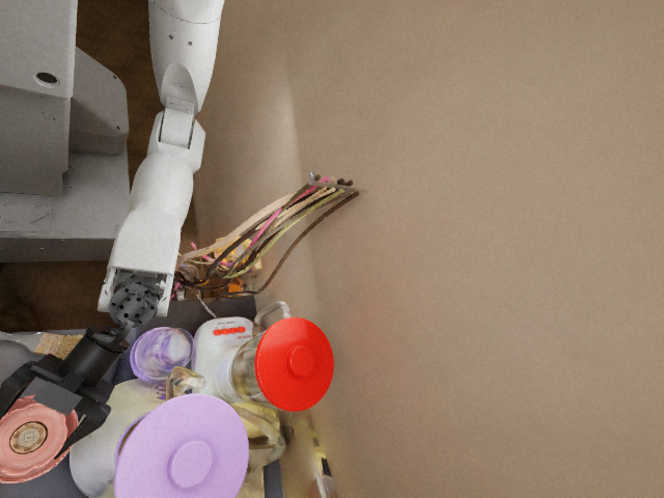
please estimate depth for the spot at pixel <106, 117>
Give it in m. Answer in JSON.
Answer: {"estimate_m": 0.959}
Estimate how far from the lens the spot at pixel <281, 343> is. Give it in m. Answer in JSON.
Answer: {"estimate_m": 0.549}
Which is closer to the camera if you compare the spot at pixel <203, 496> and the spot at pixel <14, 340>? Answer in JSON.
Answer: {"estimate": "spot at pixel <203, 496>"}
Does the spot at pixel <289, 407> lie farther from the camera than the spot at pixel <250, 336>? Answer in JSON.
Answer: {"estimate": false}
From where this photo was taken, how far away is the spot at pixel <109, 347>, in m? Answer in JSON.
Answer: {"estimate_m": 0.478}
